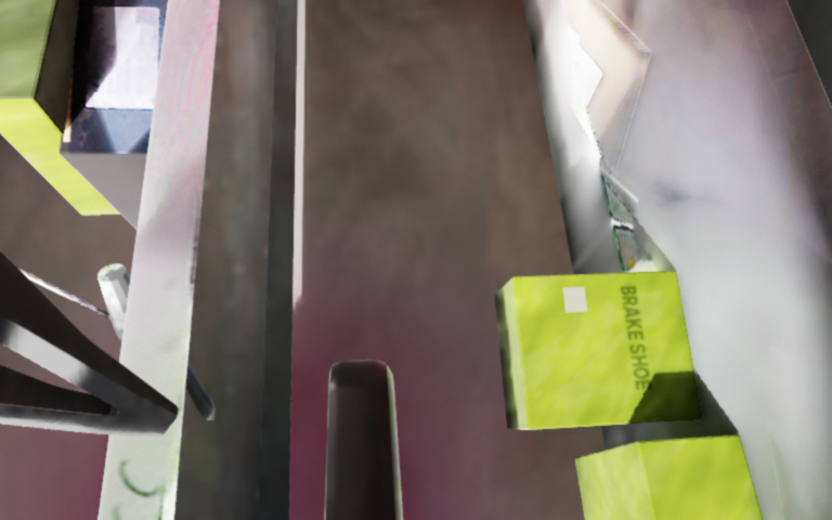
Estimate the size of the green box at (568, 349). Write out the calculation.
Actual size ≈ 15.1 cm
Edges: (500, 354), (688, 343)
Apparent size = √((688 − 500)² + (354 − 343)²) = 188 px
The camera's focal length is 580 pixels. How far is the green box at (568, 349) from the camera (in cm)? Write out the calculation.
Distance from the camera = focal length × actual size ÷ apparent size = 580 × 15.1 ÷ 188 = 46.6 cm
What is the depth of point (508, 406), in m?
0.501
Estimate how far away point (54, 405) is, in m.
0.163
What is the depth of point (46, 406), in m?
0.163
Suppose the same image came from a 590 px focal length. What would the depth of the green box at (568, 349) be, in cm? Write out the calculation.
Distance from the camera = focal length × actual size ÷ apparent size = 590 × 15.1 ÷ 188 = 47.4 cm
